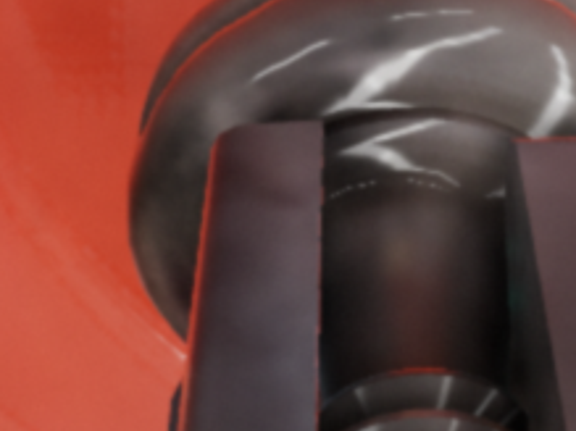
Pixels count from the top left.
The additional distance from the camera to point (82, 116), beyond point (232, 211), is 3 in.
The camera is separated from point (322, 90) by 4 in.
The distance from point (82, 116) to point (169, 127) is 2 in.
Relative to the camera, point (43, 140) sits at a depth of 6 in.
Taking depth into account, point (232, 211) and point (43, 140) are 3 in apart.
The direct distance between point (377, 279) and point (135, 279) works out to 3 in.
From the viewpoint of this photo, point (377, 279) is 4 in away.
